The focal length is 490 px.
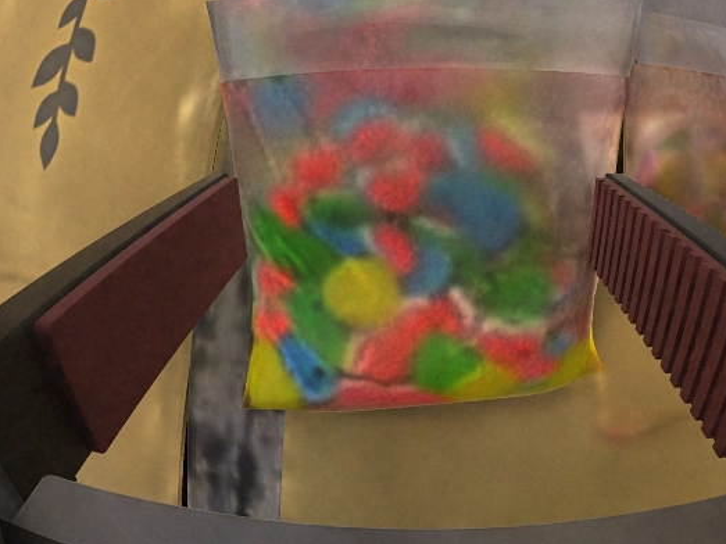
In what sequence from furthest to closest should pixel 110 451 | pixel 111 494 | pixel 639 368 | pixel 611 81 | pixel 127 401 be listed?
1. pixel 110 451
2. pixel 639 368
3. pixel 611 81
4. pixel 127 401
5. pixel 111 494

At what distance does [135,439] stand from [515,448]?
174 mm

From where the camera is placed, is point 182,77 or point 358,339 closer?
point 358,339

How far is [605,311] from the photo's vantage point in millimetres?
178

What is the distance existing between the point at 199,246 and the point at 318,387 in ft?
0.303

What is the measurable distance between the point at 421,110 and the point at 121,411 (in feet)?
0.395

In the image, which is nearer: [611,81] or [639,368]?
[611,81]

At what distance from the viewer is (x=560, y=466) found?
180mm

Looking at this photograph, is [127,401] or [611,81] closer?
[127,401]

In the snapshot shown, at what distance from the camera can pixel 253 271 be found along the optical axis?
179mm

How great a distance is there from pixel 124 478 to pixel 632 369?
24.0 cm

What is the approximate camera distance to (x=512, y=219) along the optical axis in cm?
15.5

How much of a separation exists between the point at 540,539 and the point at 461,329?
138 millimetres

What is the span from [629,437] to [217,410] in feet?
0.586

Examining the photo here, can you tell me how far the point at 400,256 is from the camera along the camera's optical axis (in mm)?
161

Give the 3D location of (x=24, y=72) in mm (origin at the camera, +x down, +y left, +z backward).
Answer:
(-122, 222, -242)

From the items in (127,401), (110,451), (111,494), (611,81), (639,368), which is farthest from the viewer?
(110,451)

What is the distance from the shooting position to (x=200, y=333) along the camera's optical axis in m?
0.206

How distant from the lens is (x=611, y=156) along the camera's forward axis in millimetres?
149

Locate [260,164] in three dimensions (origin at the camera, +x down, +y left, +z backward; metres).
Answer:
(-0.036, 0.035, -0.159)

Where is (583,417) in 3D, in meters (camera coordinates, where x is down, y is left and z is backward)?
(0.061, -0.089, -0.179)

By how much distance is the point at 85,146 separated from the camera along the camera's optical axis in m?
0.232

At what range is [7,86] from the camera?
0.803 ft
